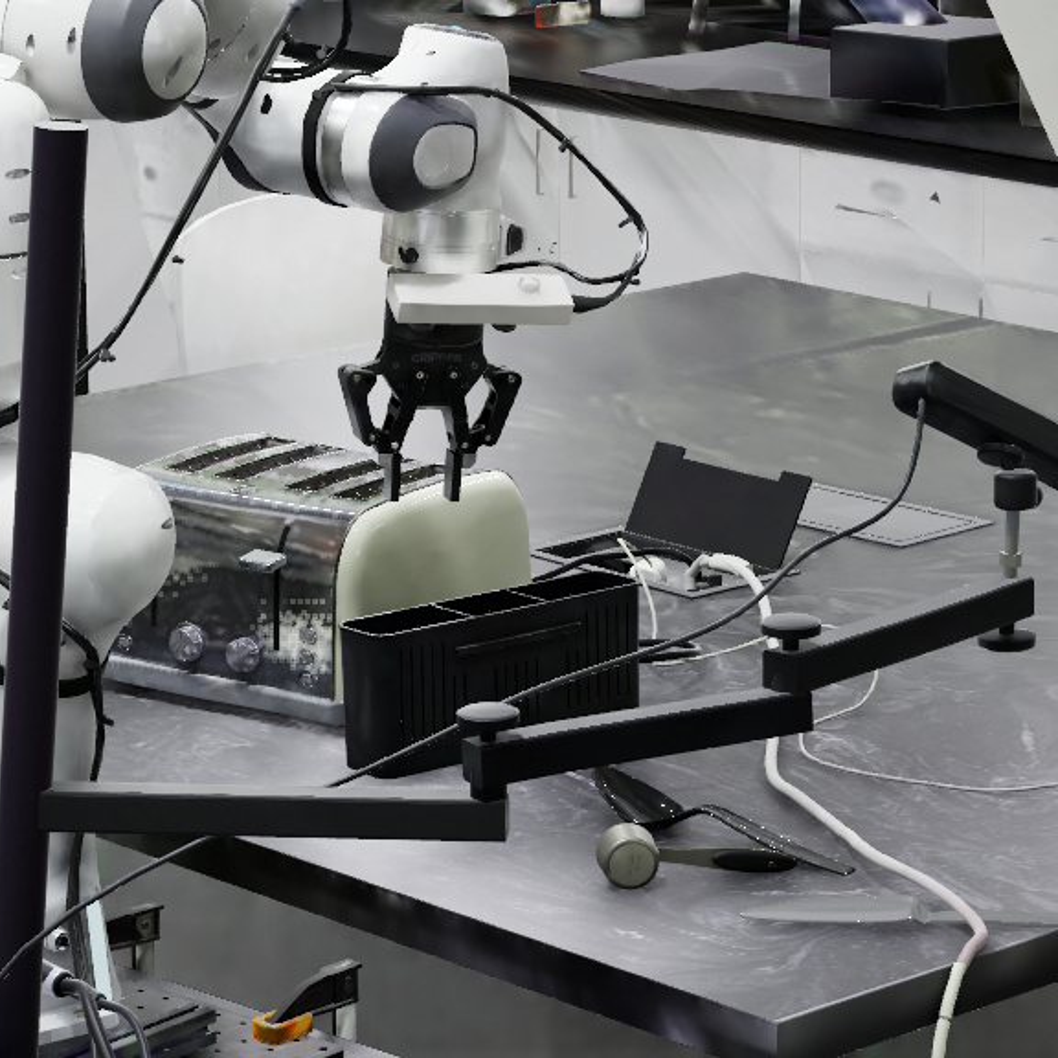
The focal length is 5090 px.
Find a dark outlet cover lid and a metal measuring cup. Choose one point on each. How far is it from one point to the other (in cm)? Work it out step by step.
Dark outlet cover lid: at (713, 520), depth ≈ 450.1 cm
Metal measuring cup: at (636, 856), depth ≈ 356.4 cm
Offset in the image plane ≈ 26.6 cm
Depth offset = 450.1 - 356.4 = 93.7 cm
Distance = sqrt(offset in the image plane^2 + depth offset^2) = sqrt(26.6^2 + 93.7^2) = 97.4 cm
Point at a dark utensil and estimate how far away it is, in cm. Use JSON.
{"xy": [647, 810], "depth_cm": 372.4}
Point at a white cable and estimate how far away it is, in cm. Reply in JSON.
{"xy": [805, 801], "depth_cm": 373.0}
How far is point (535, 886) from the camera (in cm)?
358.6
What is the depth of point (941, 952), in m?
3.434
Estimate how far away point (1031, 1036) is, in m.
3.862
